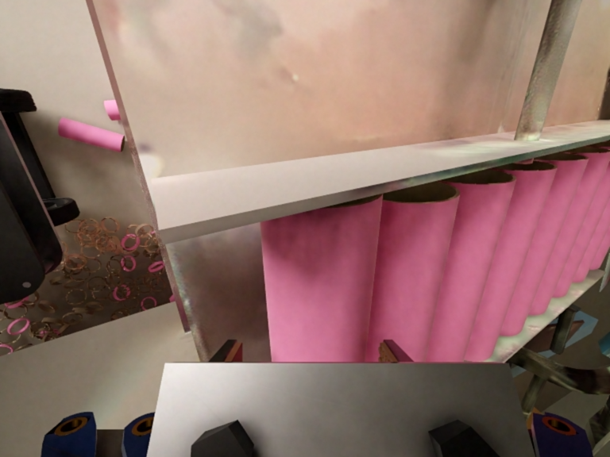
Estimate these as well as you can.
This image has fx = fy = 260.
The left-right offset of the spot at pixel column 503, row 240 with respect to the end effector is five inches right.
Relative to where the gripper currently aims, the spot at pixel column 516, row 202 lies five inches right and three inches up.
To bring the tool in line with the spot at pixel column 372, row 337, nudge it right.
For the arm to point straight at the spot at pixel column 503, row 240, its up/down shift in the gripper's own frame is two inches up.
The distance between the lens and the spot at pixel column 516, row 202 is seven inches.
